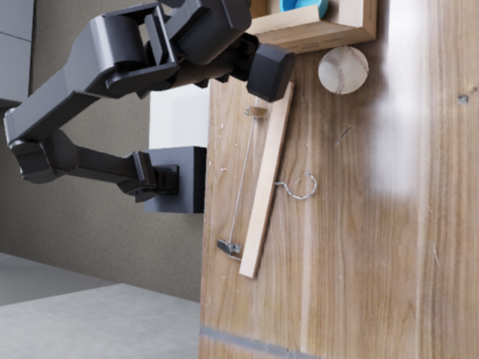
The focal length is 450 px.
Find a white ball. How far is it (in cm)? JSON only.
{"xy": [338, 76], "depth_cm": 66.7}
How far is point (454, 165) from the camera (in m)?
0.624
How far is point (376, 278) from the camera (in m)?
0.679
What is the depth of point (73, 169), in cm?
66.5
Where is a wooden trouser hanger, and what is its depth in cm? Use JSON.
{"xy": [265, 196], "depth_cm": 79.0}
